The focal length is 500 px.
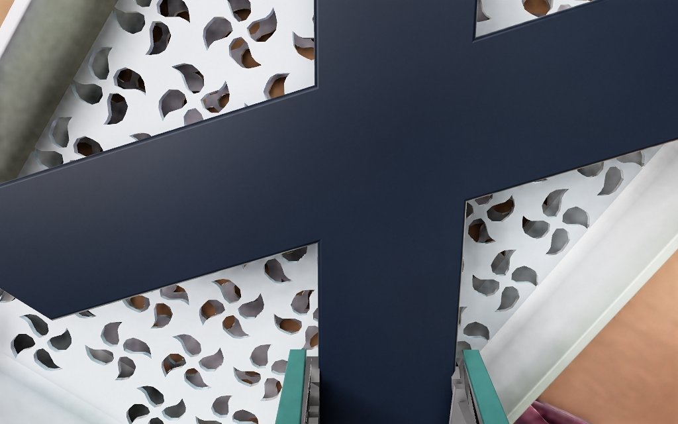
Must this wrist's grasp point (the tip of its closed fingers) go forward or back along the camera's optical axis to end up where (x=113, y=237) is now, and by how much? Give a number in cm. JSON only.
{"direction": "back", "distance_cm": 2.0}

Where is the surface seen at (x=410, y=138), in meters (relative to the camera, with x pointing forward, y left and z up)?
(0.102, -0.015, 0.015)

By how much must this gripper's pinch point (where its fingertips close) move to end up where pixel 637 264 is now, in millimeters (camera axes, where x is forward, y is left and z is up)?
(13, -73, 30)

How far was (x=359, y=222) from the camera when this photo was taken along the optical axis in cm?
10.7

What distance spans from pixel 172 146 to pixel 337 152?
0.034 metres

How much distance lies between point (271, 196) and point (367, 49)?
36 millimetres

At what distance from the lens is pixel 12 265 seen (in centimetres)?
10.8

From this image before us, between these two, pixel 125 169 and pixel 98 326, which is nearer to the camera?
pixel 125 169

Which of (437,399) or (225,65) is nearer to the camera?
(437,399)

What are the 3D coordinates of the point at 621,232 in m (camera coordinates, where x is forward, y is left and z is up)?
(0.151, -0.086, -0.006)

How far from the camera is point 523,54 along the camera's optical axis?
0.323ft

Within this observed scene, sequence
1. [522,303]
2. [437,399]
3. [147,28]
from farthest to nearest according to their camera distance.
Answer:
1. [522,303]
2. [147,28]
3. [437,399]

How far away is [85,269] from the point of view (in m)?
0.109

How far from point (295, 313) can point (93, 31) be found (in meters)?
0.104

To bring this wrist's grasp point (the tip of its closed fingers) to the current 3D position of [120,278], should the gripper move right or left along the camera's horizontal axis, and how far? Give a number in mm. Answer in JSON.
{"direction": "left", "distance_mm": 59}

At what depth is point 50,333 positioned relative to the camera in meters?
0.167

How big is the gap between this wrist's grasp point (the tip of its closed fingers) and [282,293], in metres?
0.050

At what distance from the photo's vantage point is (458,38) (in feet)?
0.321

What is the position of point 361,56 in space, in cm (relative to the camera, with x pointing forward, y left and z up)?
(9.8, -0.4, 3.1)

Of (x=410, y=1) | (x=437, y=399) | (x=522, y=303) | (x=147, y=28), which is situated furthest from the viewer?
(x=522, y=303)

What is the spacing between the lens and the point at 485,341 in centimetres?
17.0

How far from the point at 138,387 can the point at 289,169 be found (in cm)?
11.4

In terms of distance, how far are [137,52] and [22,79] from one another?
3.0 cm

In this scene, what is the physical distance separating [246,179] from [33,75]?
0.253ft

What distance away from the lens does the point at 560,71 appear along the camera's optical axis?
9.9 centimetres

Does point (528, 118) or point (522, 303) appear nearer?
point (528, 118)

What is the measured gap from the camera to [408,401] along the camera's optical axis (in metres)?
0.117
